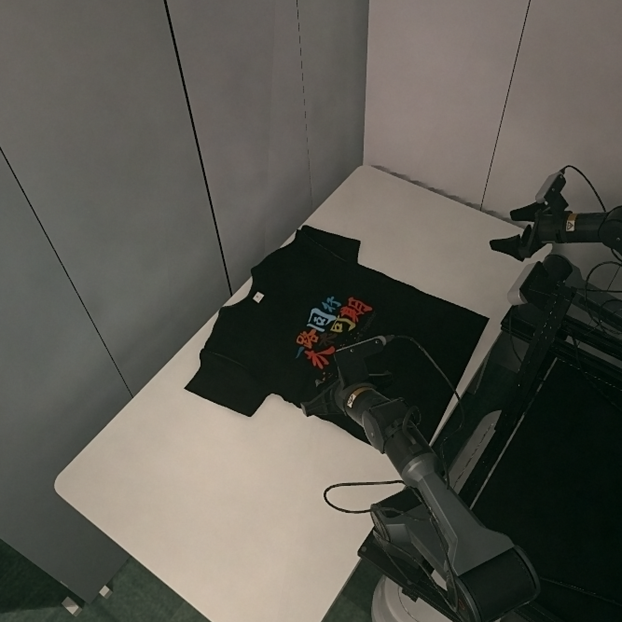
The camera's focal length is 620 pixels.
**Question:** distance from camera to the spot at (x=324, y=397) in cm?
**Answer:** 101.9

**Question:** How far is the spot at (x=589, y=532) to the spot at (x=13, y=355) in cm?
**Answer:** 111.0

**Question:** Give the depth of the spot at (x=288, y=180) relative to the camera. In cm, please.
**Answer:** 166.9

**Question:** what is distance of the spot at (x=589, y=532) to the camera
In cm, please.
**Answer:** 114.9

